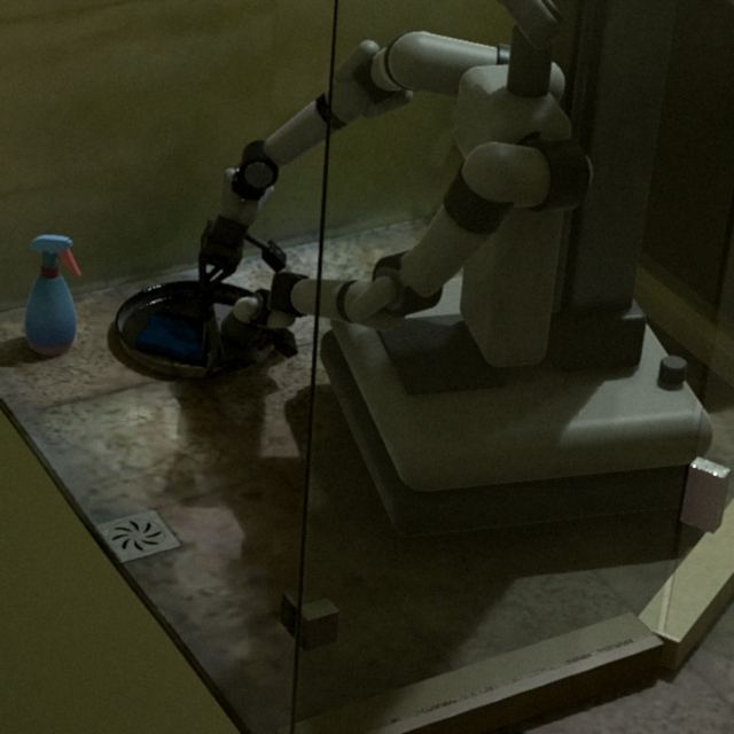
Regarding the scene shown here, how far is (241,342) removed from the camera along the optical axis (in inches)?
137.42

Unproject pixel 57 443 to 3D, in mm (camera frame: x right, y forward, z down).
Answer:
(-469, 3414, 116)

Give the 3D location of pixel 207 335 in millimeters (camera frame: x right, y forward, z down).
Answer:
(-252, 3537, -50)

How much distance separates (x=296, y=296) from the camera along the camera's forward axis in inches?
131.29

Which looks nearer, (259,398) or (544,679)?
(544,679)

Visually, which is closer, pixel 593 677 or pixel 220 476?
pixel 593 677

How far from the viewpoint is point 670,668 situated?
305.5cm

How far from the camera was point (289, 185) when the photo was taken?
3.891 m

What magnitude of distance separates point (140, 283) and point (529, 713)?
121.4cm

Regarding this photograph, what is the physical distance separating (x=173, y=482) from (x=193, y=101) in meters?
0.700

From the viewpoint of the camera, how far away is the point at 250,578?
10.397 ft

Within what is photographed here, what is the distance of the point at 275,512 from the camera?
3304 millimetres

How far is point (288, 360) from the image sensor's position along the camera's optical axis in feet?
11.975

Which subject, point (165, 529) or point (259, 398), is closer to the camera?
point (165, 529)

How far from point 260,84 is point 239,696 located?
1.207m

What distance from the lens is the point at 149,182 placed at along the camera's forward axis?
147.25 inches

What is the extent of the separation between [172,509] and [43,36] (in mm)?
782

